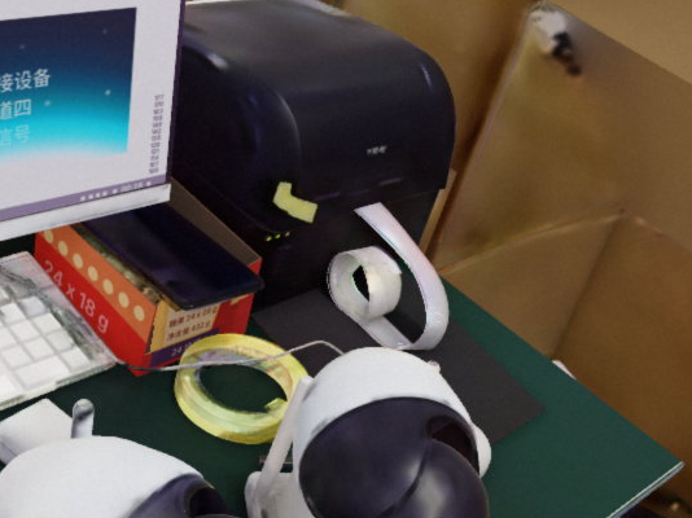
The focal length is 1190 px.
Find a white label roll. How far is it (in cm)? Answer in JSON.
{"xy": [375, 271], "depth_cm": 106.8}
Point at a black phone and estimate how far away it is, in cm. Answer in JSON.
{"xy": [219, 273], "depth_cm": 94.2}
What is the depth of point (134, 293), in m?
0.911
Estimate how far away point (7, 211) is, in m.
0.830
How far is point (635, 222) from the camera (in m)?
1.615
